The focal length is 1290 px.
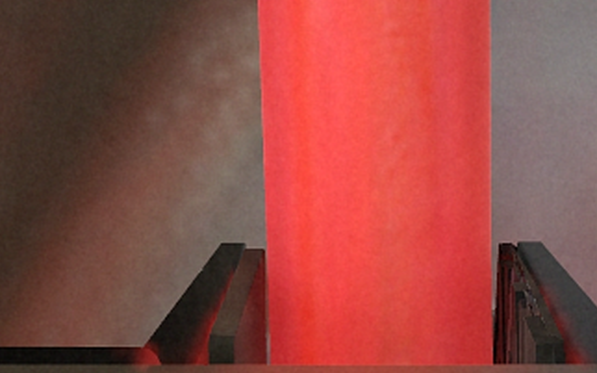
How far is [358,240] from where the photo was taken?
167 mm

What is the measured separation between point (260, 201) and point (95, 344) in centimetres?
5.8

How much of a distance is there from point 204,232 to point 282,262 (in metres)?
0.152

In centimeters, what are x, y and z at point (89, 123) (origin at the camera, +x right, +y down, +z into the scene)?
(-4.9, -1.5, 30.4)

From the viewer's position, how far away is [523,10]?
0.969 feet

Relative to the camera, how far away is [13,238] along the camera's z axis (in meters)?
0.309

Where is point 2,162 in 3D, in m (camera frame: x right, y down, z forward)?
(-0.065, -0.005, 0.286)

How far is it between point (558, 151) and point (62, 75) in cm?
11.4

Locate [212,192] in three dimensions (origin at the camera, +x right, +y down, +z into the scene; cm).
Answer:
(-2.1, 0.1, 32.3)

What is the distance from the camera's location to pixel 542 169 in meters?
0.297

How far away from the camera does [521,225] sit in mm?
300

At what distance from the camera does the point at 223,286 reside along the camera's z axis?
0.171 m

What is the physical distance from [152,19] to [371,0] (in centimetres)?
14.4

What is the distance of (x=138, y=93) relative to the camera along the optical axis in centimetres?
30.9

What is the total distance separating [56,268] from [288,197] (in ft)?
0.539

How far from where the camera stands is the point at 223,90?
31.6 centimetres

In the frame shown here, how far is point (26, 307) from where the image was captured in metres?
0.326
